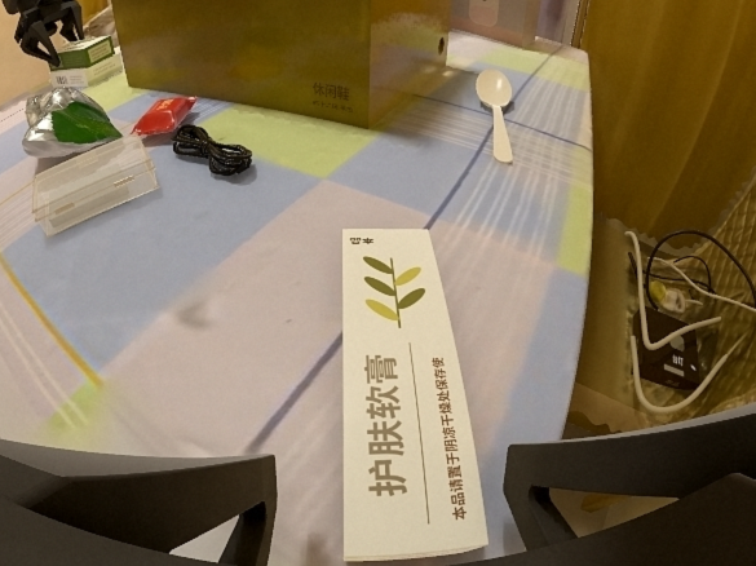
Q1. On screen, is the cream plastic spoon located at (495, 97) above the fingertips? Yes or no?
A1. Yes

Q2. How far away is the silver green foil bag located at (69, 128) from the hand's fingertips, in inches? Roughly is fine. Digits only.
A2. 13

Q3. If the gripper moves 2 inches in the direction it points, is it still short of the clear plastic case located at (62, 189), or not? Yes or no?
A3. Yes

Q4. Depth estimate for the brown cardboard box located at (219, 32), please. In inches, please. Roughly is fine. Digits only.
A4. 12

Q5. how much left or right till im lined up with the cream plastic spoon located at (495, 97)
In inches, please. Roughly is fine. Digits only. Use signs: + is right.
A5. 5

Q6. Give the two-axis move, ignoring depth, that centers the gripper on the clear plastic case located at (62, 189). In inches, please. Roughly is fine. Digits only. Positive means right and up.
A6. (-7, 4)

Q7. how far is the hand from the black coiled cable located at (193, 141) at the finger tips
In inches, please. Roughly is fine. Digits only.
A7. 10

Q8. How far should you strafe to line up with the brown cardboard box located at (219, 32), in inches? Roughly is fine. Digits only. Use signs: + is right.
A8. -5

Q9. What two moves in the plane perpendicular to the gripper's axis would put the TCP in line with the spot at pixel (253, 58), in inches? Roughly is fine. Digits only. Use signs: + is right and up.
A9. (-4, 10)

